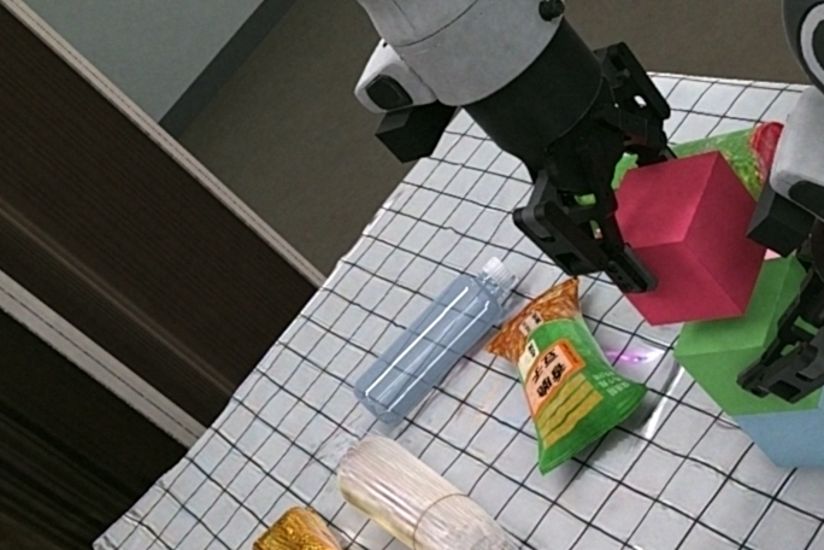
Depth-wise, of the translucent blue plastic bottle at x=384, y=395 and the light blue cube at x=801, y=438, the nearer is the light blue cube.
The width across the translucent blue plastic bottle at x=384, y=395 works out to 53 millimeters.
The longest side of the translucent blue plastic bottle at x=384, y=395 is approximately 162 millimeters.
